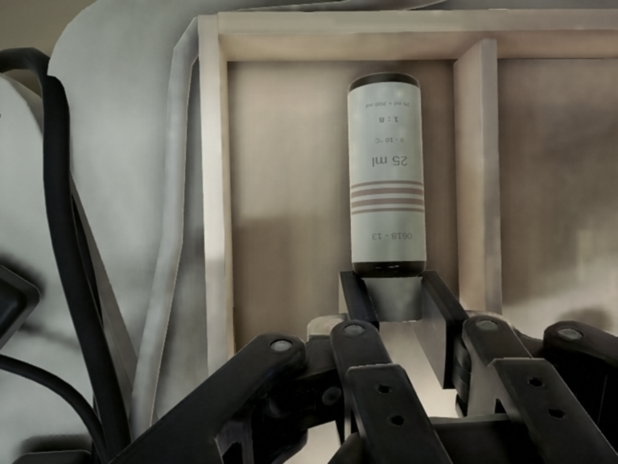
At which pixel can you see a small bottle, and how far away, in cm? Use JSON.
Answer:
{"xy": [390, 241], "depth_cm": 15.6}

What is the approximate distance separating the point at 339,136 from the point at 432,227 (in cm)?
4.7

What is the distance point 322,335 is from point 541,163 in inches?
4.36

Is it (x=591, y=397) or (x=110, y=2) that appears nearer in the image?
(x=591, y=397)

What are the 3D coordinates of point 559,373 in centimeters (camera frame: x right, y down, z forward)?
(5.9, 3.3, 12.1)

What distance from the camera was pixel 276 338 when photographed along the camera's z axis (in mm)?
123

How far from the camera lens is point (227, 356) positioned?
16.0 centimetres

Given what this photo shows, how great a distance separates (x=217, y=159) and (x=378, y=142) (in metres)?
0.050

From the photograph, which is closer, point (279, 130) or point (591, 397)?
point (591, 397)

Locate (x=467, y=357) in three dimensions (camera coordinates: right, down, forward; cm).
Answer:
(4.0, 3.1, 12.8)

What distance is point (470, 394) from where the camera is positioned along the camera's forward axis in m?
0.123

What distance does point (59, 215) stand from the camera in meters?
0.171

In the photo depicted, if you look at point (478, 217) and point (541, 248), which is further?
point (541, 248)

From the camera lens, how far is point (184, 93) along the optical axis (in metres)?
0.167

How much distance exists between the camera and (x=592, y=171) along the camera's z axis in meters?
0.190

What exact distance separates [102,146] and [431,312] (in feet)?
0.408

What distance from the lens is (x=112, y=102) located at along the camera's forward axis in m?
0.180

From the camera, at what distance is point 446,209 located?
187mm
